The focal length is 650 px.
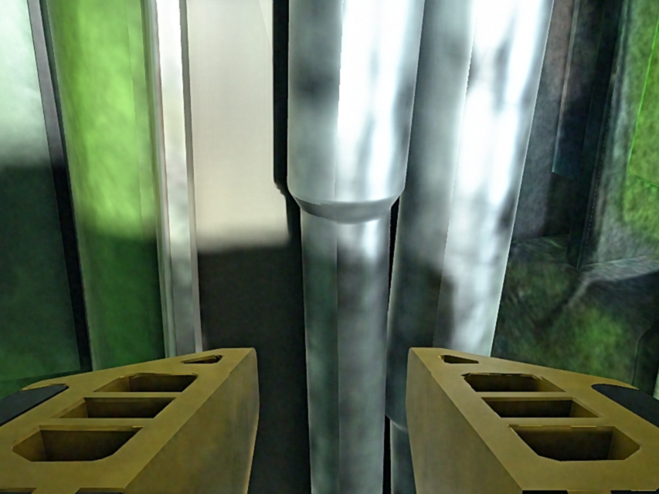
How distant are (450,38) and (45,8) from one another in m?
0.202

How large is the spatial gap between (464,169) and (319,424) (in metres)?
0.064

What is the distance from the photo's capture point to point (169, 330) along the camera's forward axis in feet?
0.448

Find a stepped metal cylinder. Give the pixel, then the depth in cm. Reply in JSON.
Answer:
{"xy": [350, 56], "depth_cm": 10.7}

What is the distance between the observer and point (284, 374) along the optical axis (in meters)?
0.155

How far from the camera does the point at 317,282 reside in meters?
0.129

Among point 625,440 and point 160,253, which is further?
point 160,253

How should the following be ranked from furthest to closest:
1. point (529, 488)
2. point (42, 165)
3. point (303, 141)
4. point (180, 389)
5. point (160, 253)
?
point (42, 165) → point (160, 253) → point (303, 141) → point (180, 389) → point (529, 488)

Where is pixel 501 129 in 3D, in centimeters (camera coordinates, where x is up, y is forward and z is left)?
(2.2, 12.2, -3.2)

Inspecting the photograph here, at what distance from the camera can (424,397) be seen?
9.8 centimetres

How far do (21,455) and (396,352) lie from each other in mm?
92

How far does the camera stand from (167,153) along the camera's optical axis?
12.0 centimetres

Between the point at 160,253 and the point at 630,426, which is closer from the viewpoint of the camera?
the point at 630,426

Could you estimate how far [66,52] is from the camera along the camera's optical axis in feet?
0.476

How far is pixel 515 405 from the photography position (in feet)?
0.259

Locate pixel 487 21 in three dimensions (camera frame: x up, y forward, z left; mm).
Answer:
(39, 113, -28)

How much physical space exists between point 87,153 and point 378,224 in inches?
2.79

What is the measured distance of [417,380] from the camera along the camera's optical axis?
104mm
